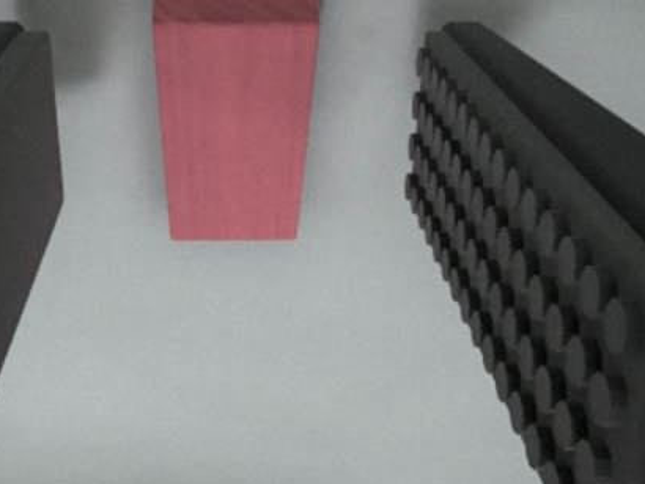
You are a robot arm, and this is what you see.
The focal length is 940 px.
- How far must you still advance to be level with the pink domino seen at (222,145)?
- The pink domino seen at (222,145) lies ahead of the gripper tips, along the gripper axis, by 1.2 cm.
- How far vertically does the surface at (348,11) sit from the gripper's forward line, in the gripper's own frame?
- Seen from the wrist camera, the surface at (348,11) sits off the gripper axis vertically, at 1.0 cm up.
- What's the left/right, up/down, in/out move that gets the jaws onto the surface at (339,351)?
- For the tool tip to get to the surface at (339,351), move it 2.1 cm right, 6.6 cm down and 5.5 cm forward.
- sideways offset the surface at (348,11) vs gripper
- The lateral offset of the surface at (348,11) from the gripper fingertips is 1.4 cm right.
